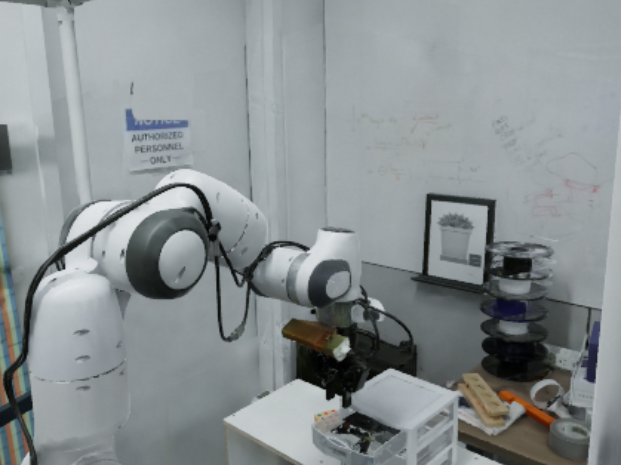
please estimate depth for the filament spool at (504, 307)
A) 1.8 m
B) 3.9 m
A
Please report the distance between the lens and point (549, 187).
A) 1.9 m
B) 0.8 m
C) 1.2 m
A
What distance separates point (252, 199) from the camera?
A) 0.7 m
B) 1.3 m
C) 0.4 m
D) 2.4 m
D
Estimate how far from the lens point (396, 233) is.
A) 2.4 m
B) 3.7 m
A
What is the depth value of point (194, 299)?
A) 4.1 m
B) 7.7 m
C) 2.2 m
C
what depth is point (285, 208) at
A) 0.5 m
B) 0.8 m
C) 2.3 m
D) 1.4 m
C
